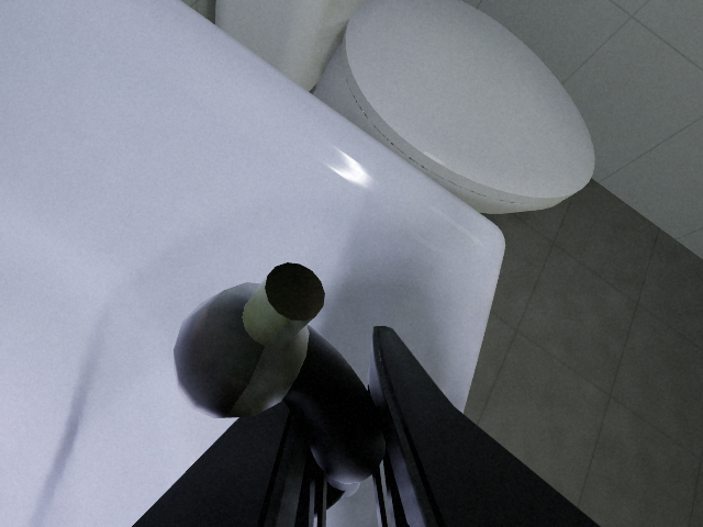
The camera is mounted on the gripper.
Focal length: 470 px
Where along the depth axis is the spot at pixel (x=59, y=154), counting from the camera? 9.0 inches.
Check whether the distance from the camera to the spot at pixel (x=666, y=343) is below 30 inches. Nope.
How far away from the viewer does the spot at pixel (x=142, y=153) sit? 9.5 inches.
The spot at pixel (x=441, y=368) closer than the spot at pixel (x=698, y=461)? Yep.
